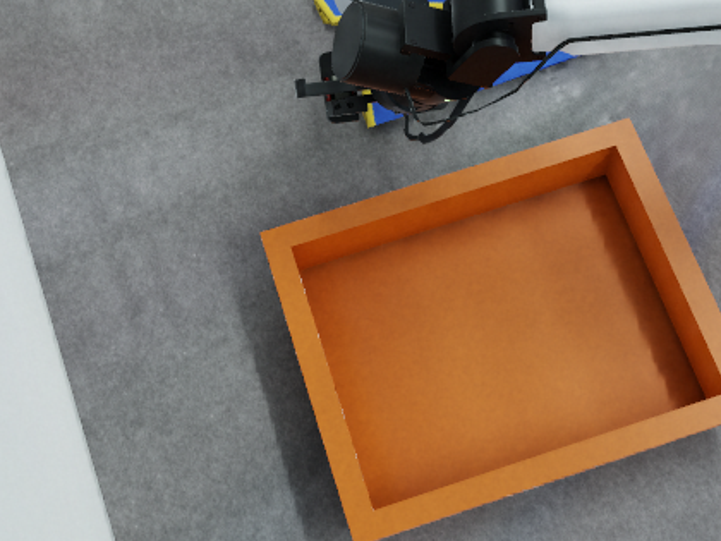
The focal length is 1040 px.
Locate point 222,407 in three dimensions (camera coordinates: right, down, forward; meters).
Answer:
(-0.122, 0.121, 0.923)

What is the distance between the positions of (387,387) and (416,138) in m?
0.220

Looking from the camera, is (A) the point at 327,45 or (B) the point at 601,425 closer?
(B) the point at 601,425

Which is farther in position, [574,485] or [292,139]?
[292,139]

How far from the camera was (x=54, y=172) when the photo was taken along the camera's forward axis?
40.07 inches

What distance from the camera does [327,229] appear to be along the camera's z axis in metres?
0.910

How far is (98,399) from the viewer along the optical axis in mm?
933

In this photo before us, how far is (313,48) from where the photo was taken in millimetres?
1050

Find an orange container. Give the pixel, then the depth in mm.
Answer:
(581, 339), 919 mm

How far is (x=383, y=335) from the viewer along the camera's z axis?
0.932 m

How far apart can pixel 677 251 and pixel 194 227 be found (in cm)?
44.0

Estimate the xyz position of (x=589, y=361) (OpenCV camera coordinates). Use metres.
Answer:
(0.201, 0.080, 0.911)

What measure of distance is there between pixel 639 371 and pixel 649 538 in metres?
0.141

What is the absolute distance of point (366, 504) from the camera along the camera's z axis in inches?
32.38

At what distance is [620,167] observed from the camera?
927 mm

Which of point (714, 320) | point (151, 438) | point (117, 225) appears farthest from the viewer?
point (117, 225)

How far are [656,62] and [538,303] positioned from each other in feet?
0.924

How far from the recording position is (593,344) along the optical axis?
36.09 inches
